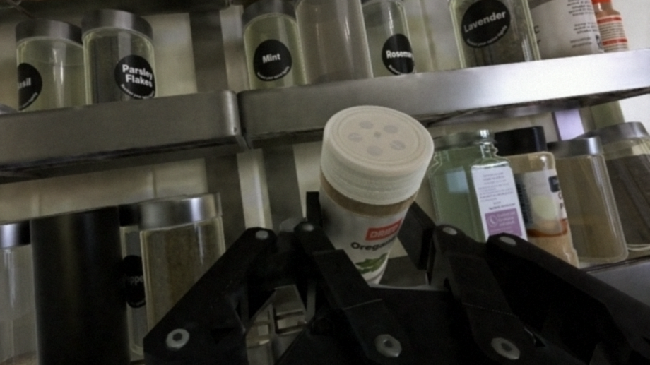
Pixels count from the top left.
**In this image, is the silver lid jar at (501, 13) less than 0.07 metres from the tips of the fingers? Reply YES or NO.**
NO.

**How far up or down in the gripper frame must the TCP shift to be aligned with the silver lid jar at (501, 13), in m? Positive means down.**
-0.108

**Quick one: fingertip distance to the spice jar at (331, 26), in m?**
0.106

